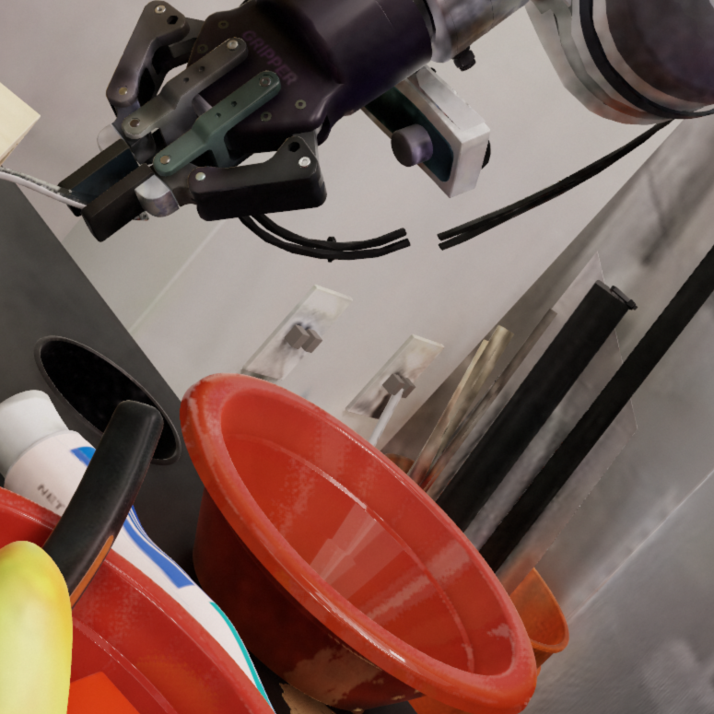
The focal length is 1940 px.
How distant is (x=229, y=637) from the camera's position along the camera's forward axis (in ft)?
2.063

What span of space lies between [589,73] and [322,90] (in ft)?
0.430

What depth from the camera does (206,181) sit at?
855 mm

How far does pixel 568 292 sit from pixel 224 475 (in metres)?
1.656

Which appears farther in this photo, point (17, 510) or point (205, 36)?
point (205, 36)

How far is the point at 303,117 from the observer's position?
866 millimetres

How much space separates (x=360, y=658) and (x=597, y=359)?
162.9 cm

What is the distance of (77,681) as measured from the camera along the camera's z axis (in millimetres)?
511

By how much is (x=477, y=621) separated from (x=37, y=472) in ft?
0.704

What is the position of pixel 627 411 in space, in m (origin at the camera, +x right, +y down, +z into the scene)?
(0.318, 0.064, 2.279)

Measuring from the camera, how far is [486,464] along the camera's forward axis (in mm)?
2191

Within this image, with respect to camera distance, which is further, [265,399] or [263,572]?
[265,399]

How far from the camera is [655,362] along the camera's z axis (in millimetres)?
2145

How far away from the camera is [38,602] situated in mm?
467

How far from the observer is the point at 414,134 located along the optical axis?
0.944m

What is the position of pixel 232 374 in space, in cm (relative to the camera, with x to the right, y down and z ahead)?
(-5.0, 0.7, 77.1)

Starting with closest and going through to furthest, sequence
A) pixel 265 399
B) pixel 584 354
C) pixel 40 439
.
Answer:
pixel 40 439, pixel 265 399, pixel 584 354
